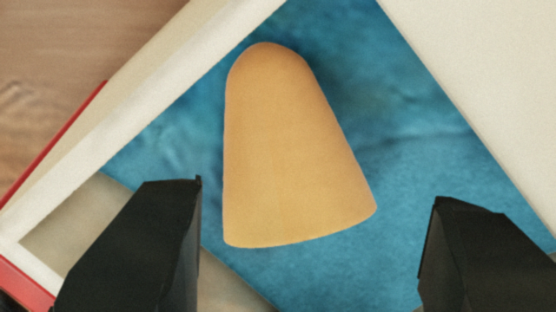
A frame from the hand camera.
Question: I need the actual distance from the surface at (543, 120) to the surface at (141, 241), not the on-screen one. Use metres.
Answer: Approx. 0.063 metres

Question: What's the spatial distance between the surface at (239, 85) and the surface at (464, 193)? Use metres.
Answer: Approx. 0.063 metres

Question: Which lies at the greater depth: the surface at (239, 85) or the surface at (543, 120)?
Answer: The surface at (239, 85)

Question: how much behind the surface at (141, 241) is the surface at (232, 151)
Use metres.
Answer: Approx. 0.039 metres

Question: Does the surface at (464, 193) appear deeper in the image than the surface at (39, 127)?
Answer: No

